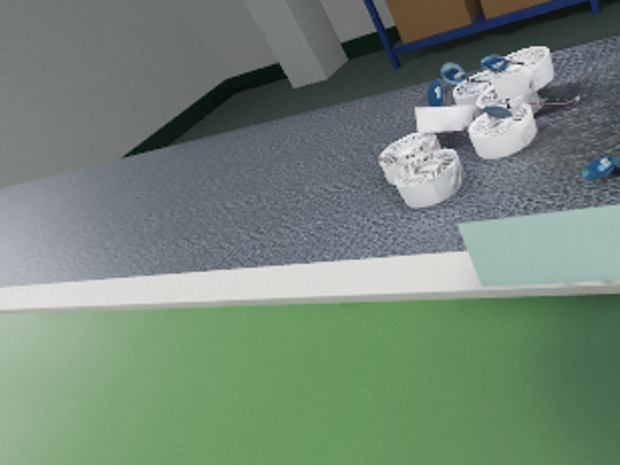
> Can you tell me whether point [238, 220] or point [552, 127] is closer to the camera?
Point [552, 127]
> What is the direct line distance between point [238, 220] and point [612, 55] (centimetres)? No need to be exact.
Roughly 55 cm
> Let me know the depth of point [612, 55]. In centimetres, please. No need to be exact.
Roughly 71 cm
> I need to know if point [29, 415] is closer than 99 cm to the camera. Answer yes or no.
Yes
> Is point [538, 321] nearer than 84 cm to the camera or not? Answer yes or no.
Yes
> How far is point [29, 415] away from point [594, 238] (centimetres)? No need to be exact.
Roughly 63 cm
